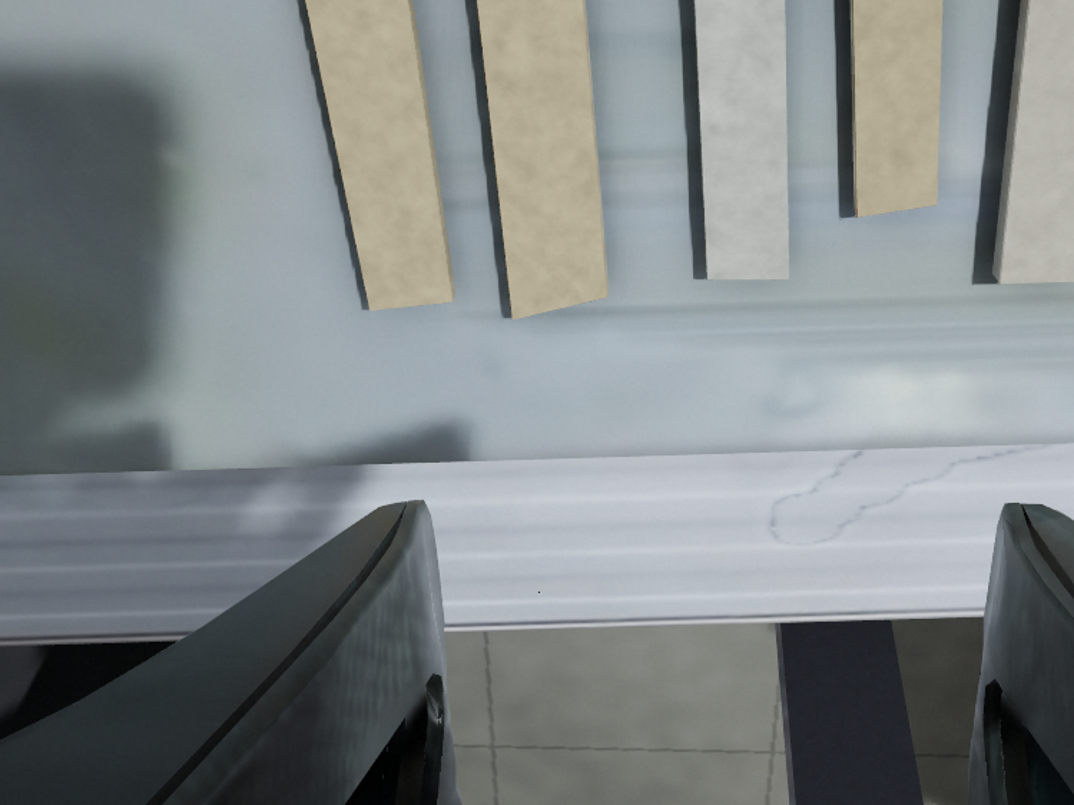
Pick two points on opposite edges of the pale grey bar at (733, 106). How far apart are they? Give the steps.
Real size ≈ 1.1 cm
Opposite edges: (698, 107), (785, 106)
Apparent size = √((785 - 698)² + (107 - 106)²) = 87 px
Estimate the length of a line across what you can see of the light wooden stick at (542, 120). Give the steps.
Real size ≈ 1.3 cm
Opposite edges: (489, 127), (594, 115)
Apparent size = √((594 - 489)² + (127 - 115)²) = 106 px
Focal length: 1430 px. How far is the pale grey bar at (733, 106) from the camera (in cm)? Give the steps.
Distance from the camera = focal length × real size / apparent size = 1430 × 1.1 / 87 = 18.1 cm
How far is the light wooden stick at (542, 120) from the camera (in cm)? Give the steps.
Distance from the camera = focal length × real size / apparent size = 1430 × 1.3 / 106 = 17.5 cm
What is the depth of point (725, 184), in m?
0.183
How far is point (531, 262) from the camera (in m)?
0.189
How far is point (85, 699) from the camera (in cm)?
6.2
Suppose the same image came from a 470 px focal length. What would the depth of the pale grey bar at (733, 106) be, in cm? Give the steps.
Distance from the camera = focal length × real size / apparent size = 470 × 1.1 / 87 = 5.9 cm
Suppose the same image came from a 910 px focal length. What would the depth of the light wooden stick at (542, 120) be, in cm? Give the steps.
Distance from the camera = focal length × real size / apparent size = 910 × 1.3 / 106 = 11.2 cm
